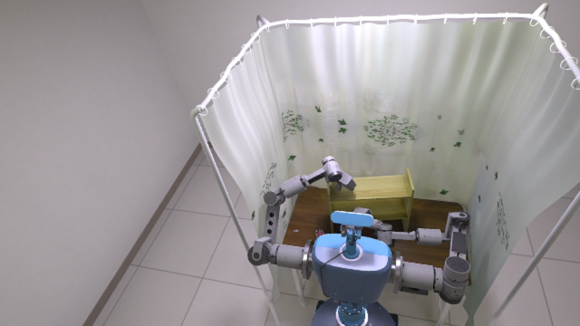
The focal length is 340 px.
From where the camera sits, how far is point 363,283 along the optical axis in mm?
1310

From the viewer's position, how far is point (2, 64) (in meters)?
1.824

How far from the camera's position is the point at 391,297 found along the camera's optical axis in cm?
238.6

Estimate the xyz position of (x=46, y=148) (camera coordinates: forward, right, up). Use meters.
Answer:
(2.099, -1.499, 0.092)

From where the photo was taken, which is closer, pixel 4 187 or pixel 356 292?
pixel 356 292

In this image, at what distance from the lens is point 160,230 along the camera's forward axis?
3093 millimetres

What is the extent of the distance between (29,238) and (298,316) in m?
1.767

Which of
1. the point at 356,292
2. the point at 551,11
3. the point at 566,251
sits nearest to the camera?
the point at 356,292

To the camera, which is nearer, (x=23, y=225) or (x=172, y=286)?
(x=23, y=225)

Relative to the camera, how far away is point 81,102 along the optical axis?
2.308m

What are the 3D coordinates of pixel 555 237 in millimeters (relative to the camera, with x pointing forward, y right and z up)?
(1091, 849, -240)

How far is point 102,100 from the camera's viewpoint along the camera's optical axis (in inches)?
97.70

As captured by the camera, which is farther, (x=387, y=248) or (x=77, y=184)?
(x=77, y=184)

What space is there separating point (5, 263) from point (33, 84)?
1.036m

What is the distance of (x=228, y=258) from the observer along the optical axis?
9.146ft

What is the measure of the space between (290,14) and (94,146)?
1727mm

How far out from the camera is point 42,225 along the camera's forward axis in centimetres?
210.9

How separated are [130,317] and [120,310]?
117 millimetres

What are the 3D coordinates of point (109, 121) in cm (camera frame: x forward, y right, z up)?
(255.4, -135.5, 30.9)

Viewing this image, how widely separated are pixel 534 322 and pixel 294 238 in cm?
163.1

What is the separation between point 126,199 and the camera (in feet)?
9.150

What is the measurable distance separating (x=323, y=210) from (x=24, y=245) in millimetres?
1785

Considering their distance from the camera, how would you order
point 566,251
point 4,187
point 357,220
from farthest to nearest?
1. point 566,251
2. point 4,187
3. point 357,220
